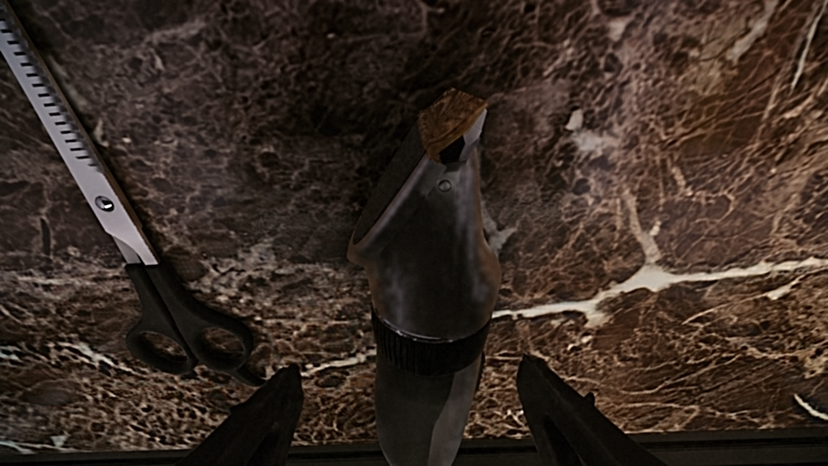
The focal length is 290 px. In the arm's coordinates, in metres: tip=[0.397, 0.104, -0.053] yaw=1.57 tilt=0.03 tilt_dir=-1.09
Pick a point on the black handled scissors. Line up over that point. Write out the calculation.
Black handled scissors: at (164, 292)
Where the gripper would land: (411, 313)
Gap right in the picture ≈ -0.097 m
Gap up in the picture ≈ 0.015 m
Picture right, in the arm's axes = (cos(yaw), sin(yaw)) = (cos(1.57), sin(1.57)) = (0.001, 1.000)
Picture up, in the arm's axes = (-sin(yaw), cos(yaw)) = (-1.000, 0.001)
Move = gap right × picture right + gap up × picture up = -0.097 × (0.001, 1.000) + 0.015 × (-1.000, 0.001) = (-0.015, -0.097) m
Target = tip + move = (0.397, 0.104) + (-0.015, -0.097) = (0.382, 0.007) m
Distance to move = √((-0.015)² + (-0.097)²) = 0.098 m
Lined up to begin with (within 0.02 m)? 0.098 ≥ 0.02, so no
